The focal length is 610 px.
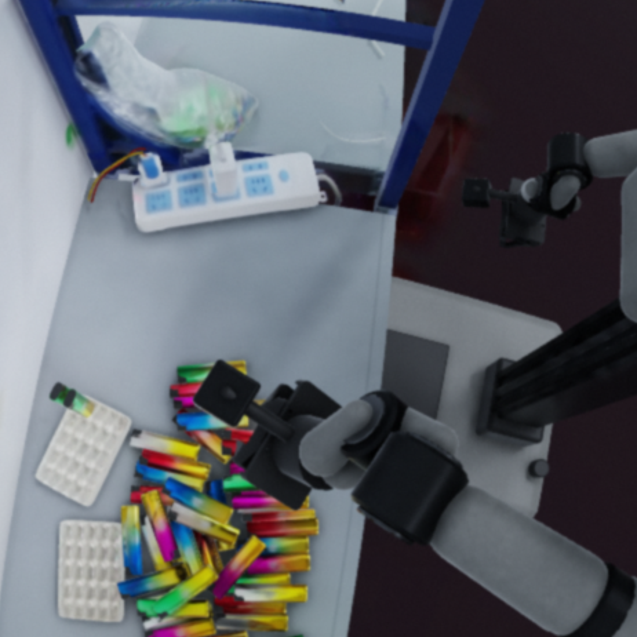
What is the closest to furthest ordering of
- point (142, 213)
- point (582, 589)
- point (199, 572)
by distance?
point (582, 589) → point (199, 572) → point (142, 213)

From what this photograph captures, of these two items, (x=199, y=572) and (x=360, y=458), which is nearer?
(x=360, y=458)

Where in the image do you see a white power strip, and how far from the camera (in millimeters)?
[171,199], 736 millimeters

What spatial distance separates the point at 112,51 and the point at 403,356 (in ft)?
2.940

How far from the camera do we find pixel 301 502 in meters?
0.527

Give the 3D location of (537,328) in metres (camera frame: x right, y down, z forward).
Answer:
(0.505, 0.019, 1.354)

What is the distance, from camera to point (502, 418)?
1.186 m

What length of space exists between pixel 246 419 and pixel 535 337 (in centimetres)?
89.3

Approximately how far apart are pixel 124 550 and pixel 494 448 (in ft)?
2.864

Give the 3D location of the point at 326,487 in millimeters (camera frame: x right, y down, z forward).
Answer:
(7, 138, 488)

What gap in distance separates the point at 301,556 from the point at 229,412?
0.258 metres

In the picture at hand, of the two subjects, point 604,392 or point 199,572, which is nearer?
point 199,572

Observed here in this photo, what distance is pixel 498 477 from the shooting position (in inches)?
48.88

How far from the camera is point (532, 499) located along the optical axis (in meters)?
1.236

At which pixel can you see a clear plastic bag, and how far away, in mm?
[189,105], 707 mm

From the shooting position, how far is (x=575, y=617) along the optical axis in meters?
0.339

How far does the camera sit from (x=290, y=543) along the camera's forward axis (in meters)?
0.645

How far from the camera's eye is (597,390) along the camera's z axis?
878mm

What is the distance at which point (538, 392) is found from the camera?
3.253 feet
